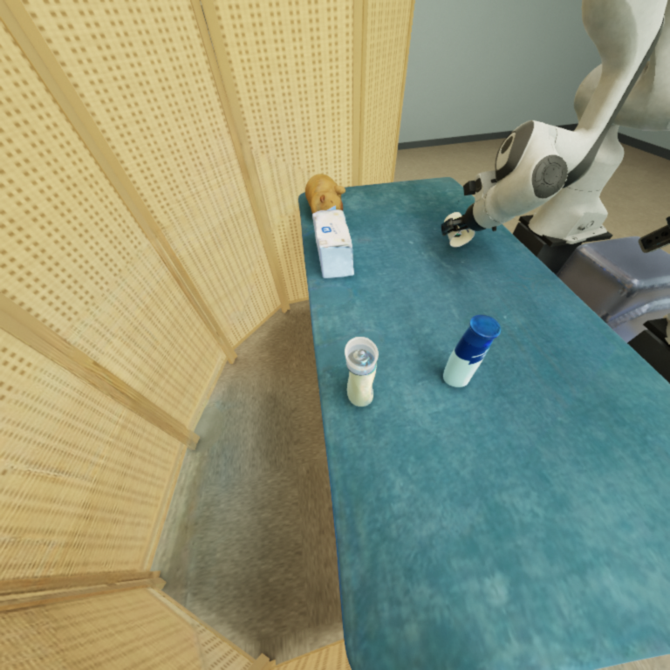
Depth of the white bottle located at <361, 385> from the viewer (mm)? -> About 457 mm
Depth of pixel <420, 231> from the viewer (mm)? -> About 916 mm
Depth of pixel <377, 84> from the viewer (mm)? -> About 1126 mm
